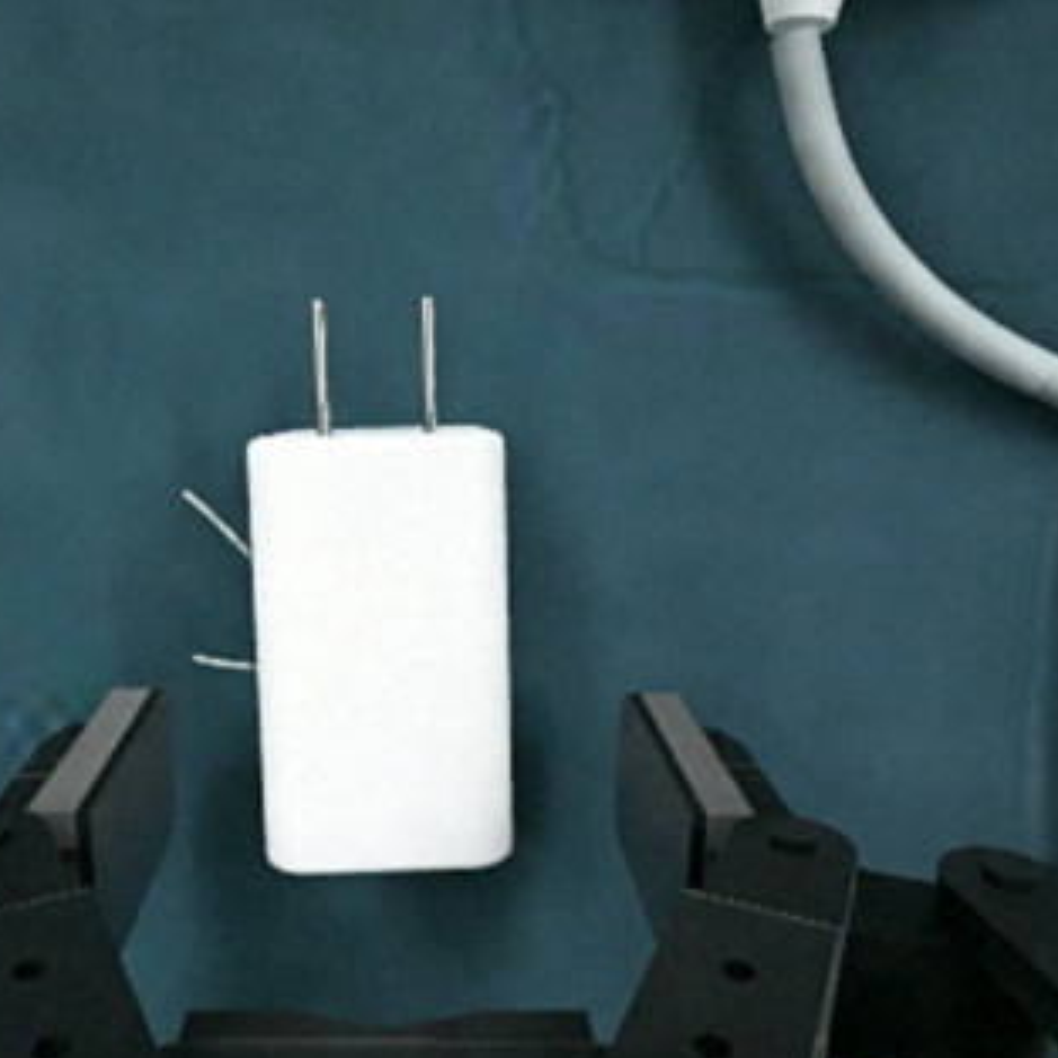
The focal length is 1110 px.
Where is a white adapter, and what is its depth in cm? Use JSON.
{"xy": [414, 630], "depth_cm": 12.5}
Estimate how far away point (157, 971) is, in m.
0.18
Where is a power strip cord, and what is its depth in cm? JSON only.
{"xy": [796, 65], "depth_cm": 15.0}
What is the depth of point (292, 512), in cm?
12.3
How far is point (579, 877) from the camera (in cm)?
18.1
